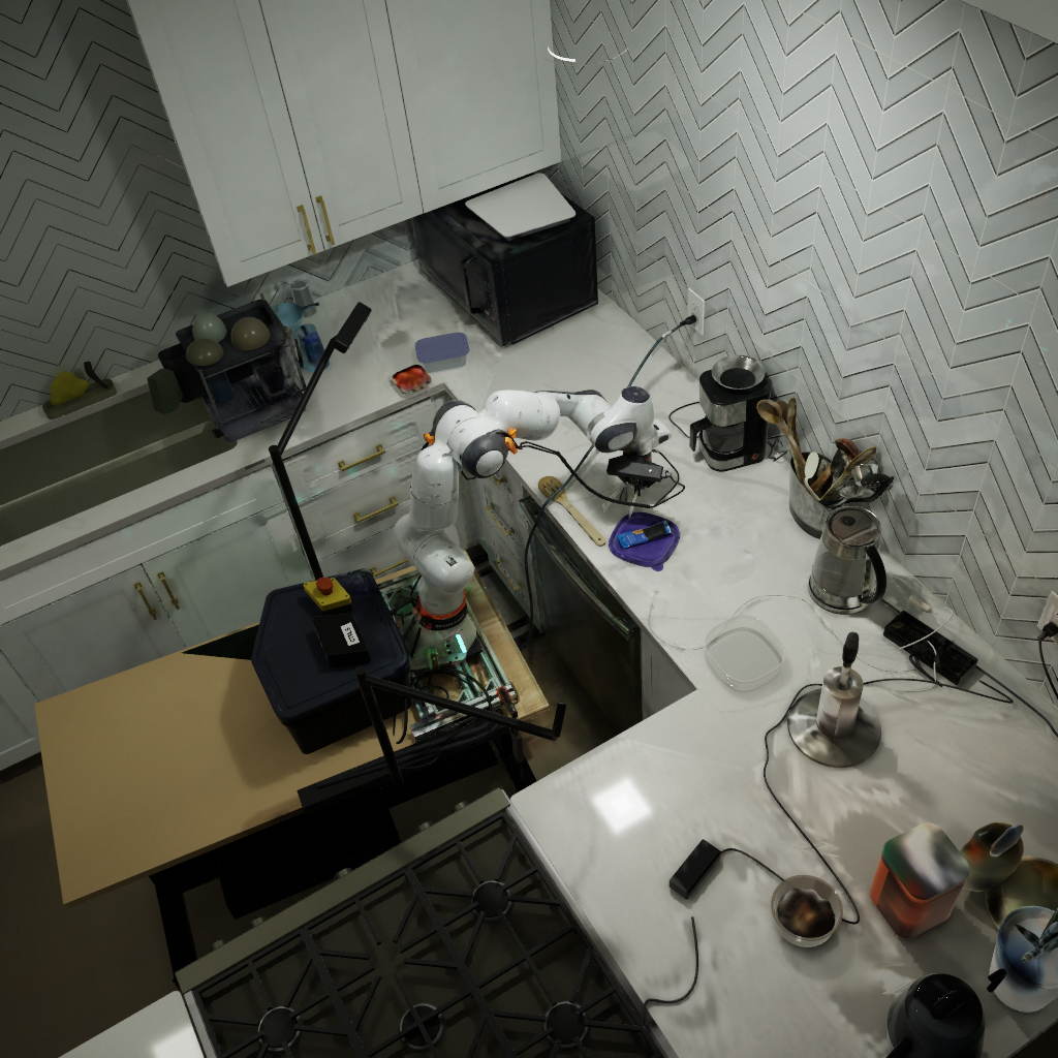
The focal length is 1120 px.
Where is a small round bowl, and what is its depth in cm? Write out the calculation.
Pixel: (808, 924)
Opposite edges: (798, 875), (816, 945)
Size in pixels = √((816 - 798)² + (945 - 875)²) = 72 px
Real size ≈ 13.4 cm
Distance from the camera = focal length × real size / size in pixels = 1120 × 13.4 / 72 = 208.4 cm
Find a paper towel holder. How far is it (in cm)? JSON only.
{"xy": [866, 735], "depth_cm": 247.4}
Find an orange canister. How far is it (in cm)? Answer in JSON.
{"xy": [905, 897], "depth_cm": 208.1}
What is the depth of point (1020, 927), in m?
1.884
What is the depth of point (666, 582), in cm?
283.0
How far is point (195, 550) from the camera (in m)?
3.387
